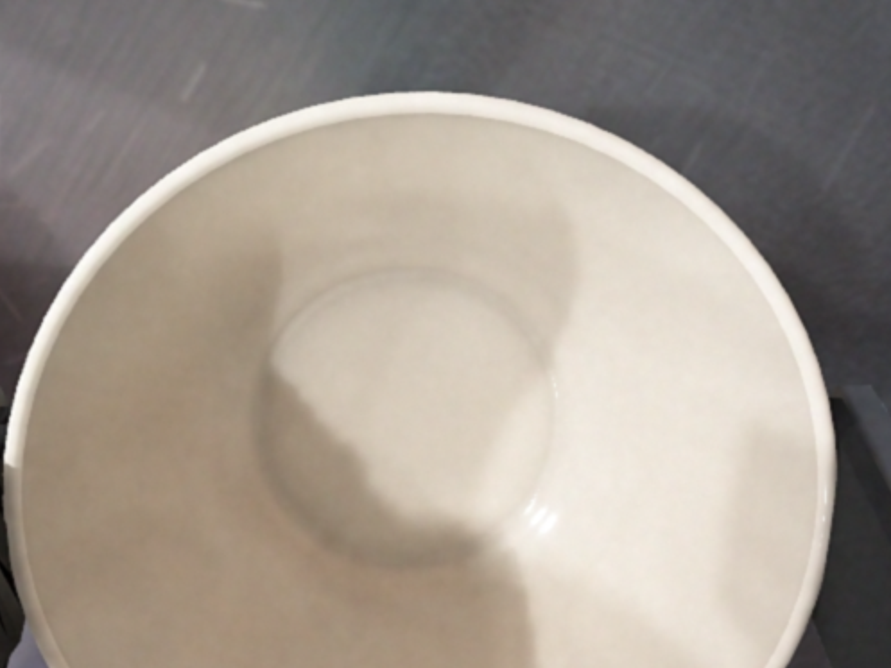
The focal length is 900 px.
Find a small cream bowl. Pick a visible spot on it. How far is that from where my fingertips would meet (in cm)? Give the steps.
Where the fingertips would meet: pixel (416, 448), depth ~ 11.0 cm
Small cream bowl: pixel (474, 484), depth ~ 14.5 cm
Ahead = object depth - fingertip depth = 14.5 - 11.0 = 3.5 cm
Right of the fingertips ~ 1.1 cm
Down from the fingertips ~ 0.7 cm
Total distance = sqrt(ahead**2 + right**2 + down**2) = sqrt(3.5**2 + 1.1**2 + 0.7**2) = 3.7 cm
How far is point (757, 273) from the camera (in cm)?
9.2
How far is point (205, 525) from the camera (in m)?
0.135
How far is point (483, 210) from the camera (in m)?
0.121
